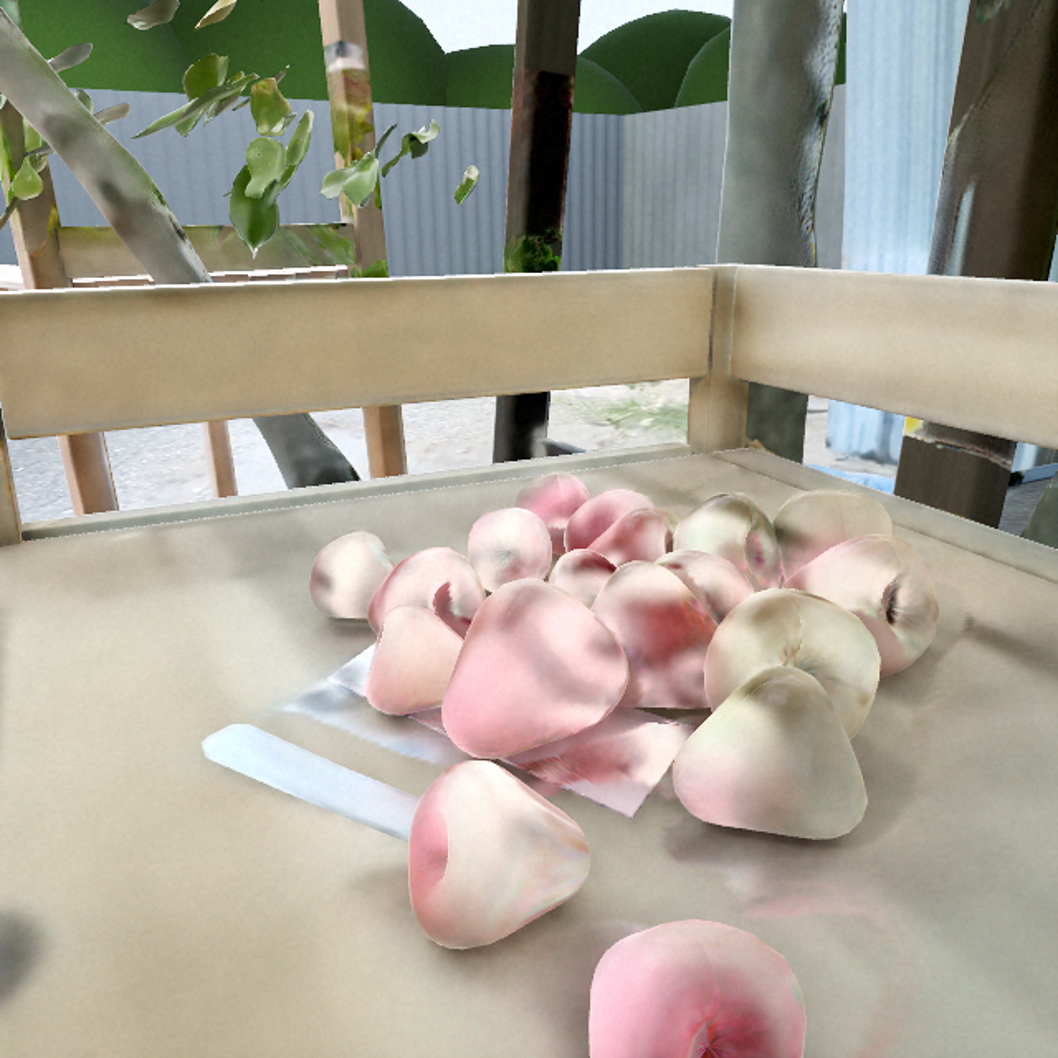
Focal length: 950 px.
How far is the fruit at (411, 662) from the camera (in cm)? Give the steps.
Physical size: about 2.8 cm
Edge pixels: (395, 713), (429, 611)
Size in the image = sqrt((429 - 395)^2 + (713 - 611)^2) = 108 px
Distance from the camera = focal length * physical size / size in the image = 950 * 2.8 / 108 = 24.6 cm
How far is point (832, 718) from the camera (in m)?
0.192
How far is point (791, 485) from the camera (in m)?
0.474
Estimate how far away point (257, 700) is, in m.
0.268
